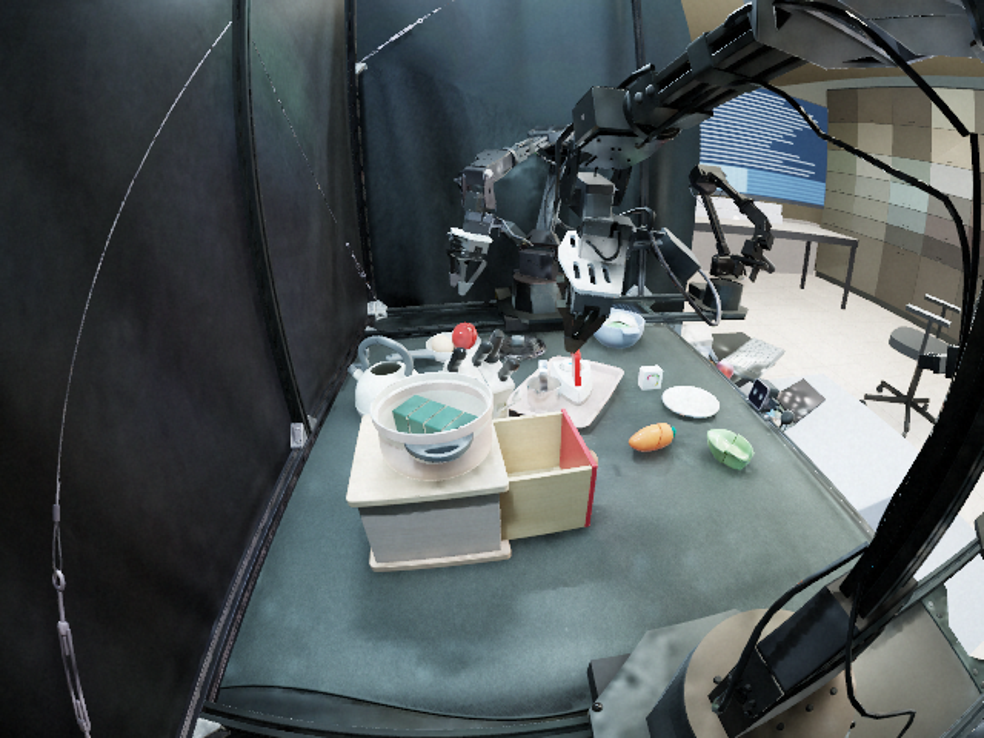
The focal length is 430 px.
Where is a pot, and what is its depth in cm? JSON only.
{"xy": [472, 397], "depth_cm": 44.4}
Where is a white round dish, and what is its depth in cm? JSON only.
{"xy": [701, 408], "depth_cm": 65.7}
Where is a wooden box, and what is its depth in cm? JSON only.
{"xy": [458, 512], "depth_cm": 38.8}
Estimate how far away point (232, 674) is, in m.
0.28
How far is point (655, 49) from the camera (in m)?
0.90
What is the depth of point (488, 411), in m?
0.38
